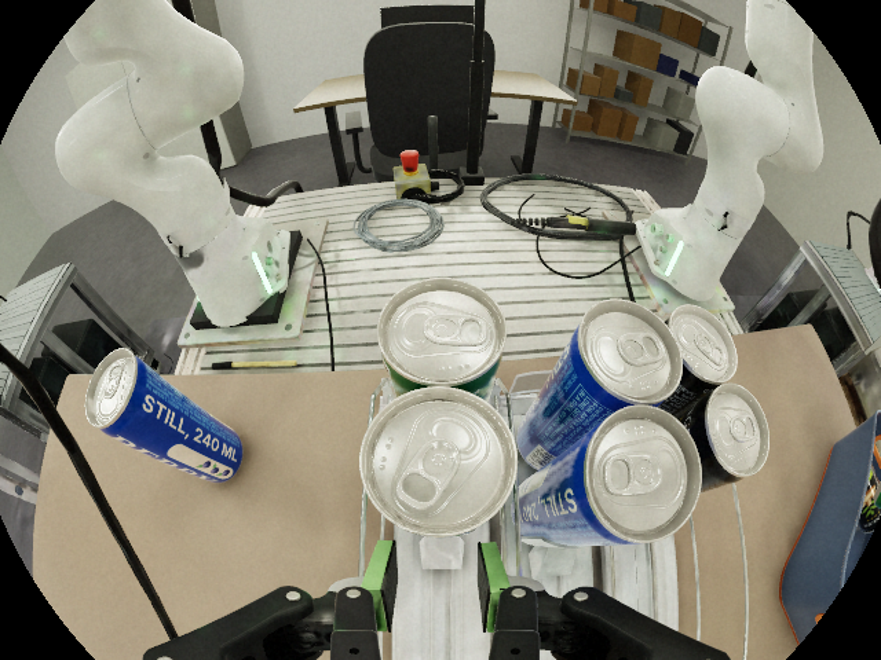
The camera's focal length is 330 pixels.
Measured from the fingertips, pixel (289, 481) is 15 centimetres away.
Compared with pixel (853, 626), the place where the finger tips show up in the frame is higher.
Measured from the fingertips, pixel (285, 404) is 19 centimetres away.
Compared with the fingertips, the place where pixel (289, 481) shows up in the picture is higher.
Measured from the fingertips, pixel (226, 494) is 20 centimetres away.
